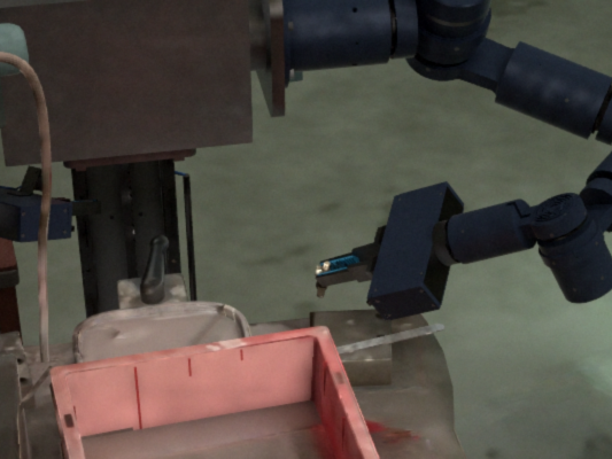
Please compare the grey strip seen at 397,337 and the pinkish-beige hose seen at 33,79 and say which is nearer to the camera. pinkish-beige hose
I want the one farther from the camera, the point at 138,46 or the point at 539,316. point at 539,316
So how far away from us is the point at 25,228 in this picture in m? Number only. 1.96
